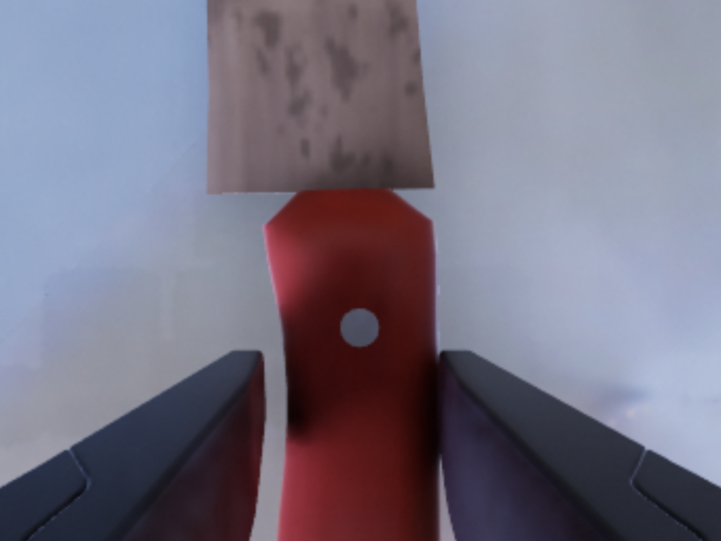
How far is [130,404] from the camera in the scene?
0.444 ft

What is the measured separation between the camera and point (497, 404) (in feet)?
0.22

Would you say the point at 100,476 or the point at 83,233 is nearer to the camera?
the point at 100,476

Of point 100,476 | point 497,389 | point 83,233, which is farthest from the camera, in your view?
point 83,233

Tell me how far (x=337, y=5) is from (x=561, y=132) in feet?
0.23

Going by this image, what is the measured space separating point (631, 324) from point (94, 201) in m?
0.11

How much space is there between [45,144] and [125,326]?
0.04 meters

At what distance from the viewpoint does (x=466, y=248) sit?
0.14 m

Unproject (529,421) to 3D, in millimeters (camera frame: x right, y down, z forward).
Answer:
(16, 14, 64)

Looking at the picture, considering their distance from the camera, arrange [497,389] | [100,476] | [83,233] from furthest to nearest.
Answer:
1. [83,233]
2. [497,389]
3. [100,476]

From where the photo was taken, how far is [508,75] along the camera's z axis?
5.50 inches

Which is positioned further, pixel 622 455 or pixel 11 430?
pixel 11 430

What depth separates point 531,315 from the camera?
5.61 inches

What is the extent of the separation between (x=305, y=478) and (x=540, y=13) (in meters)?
0.10

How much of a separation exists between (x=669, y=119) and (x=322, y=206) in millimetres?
93

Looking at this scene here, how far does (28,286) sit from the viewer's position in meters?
0.13

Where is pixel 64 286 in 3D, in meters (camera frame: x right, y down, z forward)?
(-0.059, 0.003, 0.133)

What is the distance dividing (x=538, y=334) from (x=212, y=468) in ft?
0.31

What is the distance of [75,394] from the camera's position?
13.4cm

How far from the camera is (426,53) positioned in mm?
138

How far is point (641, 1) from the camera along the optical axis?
5.58 inches

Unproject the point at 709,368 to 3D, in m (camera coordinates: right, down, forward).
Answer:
(0.074, 0.021, 0.147)

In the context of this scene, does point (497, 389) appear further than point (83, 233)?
No
